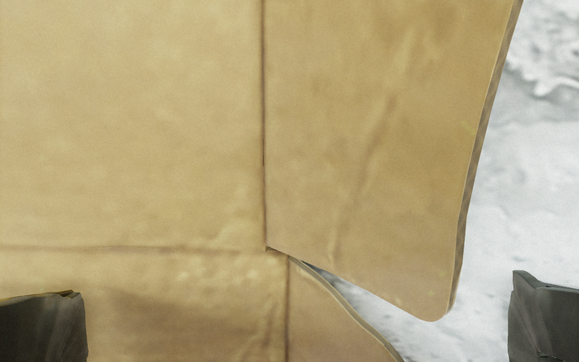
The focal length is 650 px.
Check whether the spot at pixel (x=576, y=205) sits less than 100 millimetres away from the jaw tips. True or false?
True
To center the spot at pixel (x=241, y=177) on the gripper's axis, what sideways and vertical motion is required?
Left by 10 millimetres, then up by 24 millimetres
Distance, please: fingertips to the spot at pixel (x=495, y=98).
Around 52 millimetres
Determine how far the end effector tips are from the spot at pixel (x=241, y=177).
Around 27 millimetres
